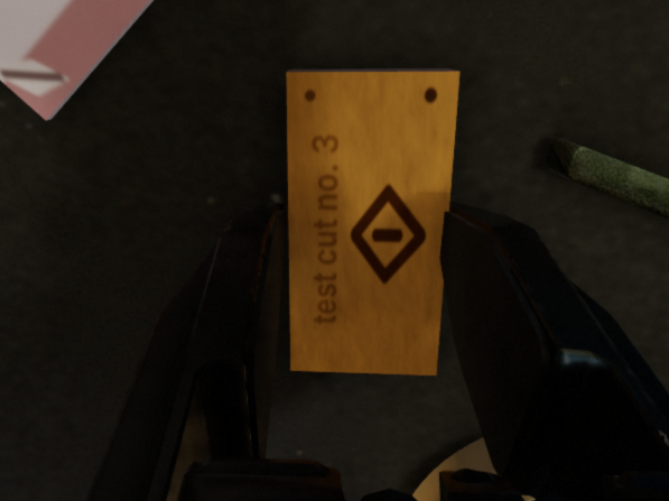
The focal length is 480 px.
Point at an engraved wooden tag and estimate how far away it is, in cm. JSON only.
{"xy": [344, 275], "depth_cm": 10.5}
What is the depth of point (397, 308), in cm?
10.6
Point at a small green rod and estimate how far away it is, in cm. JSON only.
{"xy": [611, 170], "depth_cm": 10.3}
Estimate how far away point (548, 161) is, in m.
0.112
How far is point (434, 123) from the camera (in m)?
0.095
